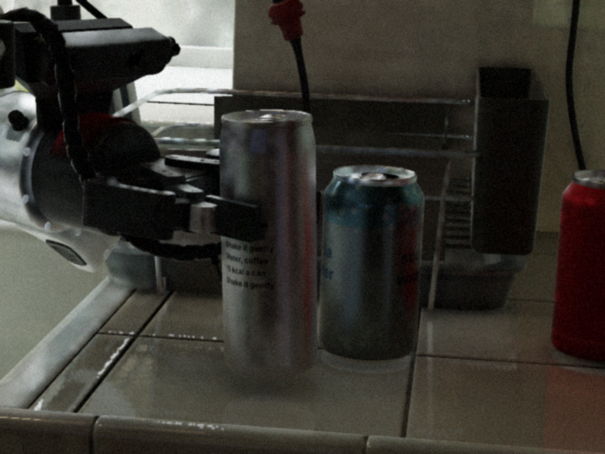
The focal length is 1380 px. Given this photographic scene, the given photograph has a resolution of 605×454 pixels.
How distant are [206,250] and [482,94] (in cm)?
49.2

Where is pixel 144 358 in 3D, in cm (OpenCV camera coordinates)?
(-10.3, 8.5, 89.6)

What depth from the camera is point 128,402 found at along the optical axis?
81.4 cm

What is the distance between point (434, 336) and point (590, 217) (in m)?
0.15

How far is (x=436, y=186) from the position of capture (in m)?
0.99

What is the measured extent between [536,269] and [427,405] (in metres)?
0.37

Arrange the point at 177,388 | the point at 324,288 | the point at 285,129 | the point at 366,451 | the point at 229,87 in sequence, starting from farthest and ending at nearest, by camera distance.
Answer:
the point at 229,87 > the point at 324,288 > the point at 177,388 > the point at 285,129 > the point at 366,451

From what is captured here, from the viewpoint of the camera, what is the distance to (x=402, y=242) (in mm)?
879

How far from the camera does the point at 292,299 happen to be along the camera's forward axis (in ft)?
2.66

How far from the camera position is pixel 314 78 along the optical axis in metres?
1.30

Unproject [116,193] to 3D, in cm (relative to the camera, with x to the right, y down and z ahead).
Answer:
(-10.9, -2.0, 80.2)

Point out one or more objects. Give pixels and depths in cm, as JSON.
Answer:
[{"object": "silver can", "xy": [276, 263], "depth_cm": 80.2}, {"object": "dish rack cutlery holder", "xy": [518, 123], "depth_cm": 97.7}]

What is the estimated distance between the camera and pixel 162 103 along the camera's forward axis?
1437mm

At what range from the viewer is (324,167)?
0.99 metres

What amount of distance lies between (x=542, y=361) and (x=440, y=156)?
16.6 centimetres

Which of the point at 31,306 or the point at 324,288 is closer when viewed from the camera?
the point at 324,288

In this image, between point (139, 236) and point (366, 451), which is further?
point (139, 236)

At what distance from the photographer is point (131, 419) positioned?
2.502ft
